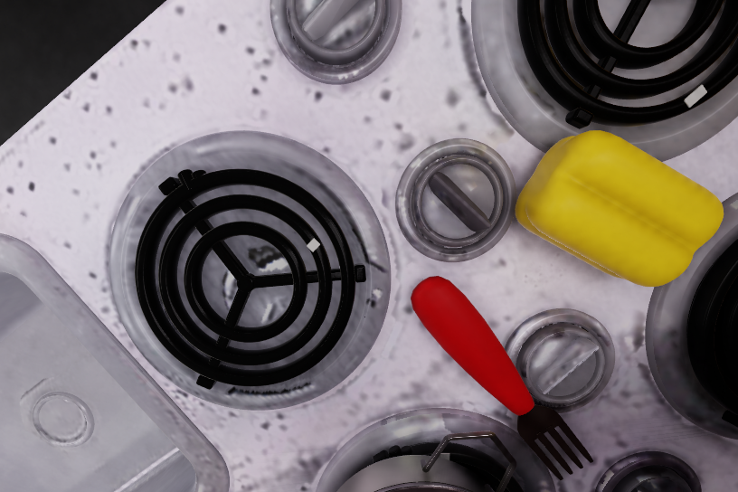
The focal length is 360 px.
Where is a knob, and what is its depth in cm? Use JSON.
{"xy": [449, 202], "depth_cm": 16.0}
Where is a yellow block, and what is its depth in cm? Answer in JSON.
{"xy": [609, 193], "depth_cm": 13.4}
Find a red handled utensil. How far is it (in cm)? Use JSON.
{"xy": [500, 377], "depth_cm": 17.1}
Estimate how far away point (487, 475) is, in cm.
19.5
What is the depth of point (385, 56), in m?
0.154
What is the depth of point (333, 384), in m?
0.183
